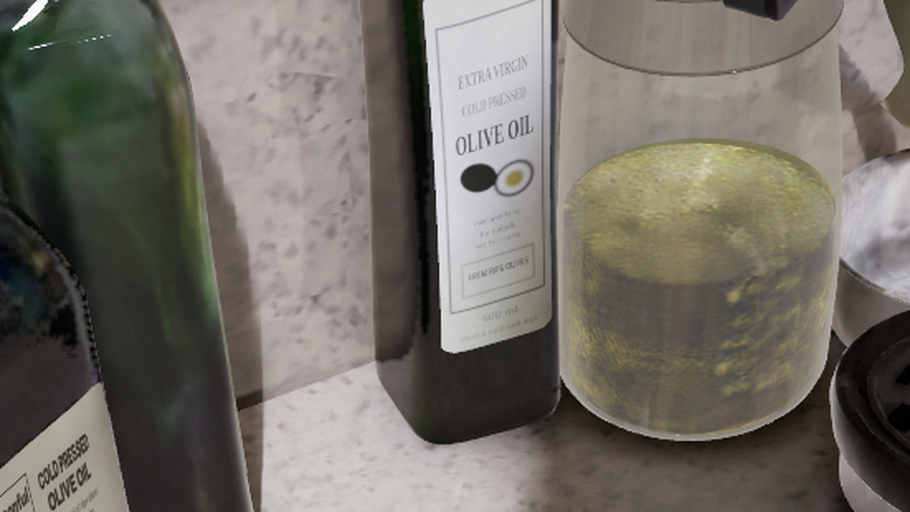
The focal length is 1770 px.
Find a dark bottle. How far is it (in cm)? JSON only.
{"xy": [446, 174], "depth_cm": 55.4}
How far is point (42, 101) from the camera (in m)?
0.472
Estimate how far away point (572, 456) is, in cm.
61.6
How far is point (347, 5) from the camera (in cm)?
58.0
